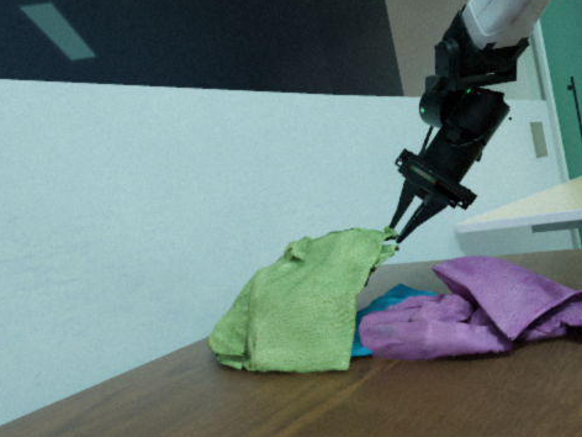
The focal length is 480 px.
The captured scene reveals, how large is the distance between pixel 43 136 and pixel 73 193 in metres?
0.075

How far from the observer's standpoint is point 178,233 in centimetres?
71.0

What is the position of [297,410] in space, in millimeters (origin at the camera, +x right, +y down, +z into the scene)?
(6, 154, 386)

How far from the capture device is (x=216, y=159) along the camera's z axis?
0.778 metres

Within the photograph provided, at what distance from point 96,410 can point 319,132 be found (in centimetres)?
65.5

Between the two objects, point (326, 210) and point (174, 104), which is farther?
point (326, 210)

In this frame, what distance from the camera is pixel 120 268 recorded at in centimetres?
64.1

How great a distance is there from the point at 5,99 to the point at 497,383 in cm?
59.0

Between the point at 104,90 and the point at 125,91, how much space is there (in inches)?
1.18

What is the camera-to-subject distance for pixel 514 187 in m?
1.646

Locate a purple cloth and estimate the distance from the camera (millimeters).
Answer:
[529, 296], 422 millimeters

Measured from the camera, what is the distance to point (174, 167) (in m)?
0.721

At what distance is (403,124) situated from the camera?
1202 millimetres

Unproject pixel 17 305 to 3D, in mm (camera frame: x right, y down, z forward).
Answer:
(-304, 97, 552)

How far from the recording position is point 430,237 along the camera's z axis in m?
1.224

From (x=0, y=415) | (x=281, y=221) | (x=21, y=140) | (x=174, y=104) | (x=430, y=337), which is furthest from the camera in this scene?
(x=281, y=221)

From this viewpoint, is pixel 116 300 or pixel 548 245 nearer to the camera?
pixel 116 300

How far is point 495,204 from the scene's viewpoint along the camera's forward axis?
1.517m

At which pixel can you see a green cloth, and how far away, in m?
[315, 321], 0.482 m
